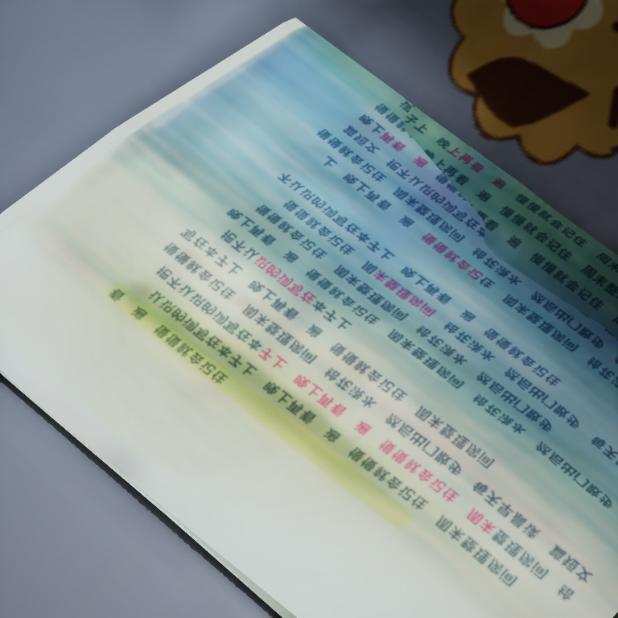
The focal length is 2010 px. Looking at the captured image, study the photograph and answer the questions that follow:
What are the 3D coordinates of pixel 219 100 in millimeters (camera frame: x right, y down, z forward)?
(-24, -56, 534)

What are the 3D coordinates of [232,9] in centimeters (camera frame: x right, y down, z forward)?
(-2.2, -8.5, 57.2)

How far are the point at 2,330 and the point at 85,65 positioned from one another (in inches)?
3.85

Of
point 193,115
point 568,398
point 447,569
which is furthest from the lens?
point 193,115

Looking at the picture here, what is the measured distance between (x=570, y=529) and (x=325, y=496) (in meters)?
0.057

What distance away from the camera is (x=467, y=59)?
566 mm

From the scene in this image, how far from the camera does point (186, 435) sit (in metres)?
0.473

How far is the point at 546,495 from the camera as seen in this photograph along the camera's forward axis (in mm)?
466

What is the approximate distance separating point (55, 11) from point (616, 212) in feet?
0.547

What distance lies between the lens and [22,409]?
479mm

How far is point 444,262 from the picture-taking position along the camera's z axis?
20.05 inches

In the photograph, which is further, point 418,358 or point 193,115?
point 193,115

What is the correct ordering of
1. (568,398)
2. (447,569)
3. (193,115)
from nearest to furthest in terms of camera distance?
1. (447,569)
2. (568,398)
3. (193,115)

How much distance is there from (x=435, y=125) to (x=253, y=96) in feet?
0.163

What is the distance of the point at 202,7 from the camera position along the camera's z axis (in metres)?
0.571

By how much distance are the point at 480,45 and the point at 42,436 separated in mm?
181

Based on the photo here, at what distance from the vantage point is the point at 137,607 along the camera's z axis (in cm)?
45.0

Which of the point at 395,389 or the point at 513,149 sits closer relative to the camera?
the point at 395,389

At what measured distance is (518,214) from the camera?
0.522 m

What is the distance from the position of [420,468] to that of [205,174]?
102mm

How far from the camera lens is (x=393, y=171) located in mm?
527

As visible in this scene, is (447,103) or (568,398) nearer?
(568,398)

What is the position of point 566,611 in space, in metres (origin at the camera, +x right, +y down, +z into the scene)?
(0.058, 0.068, 0.451)
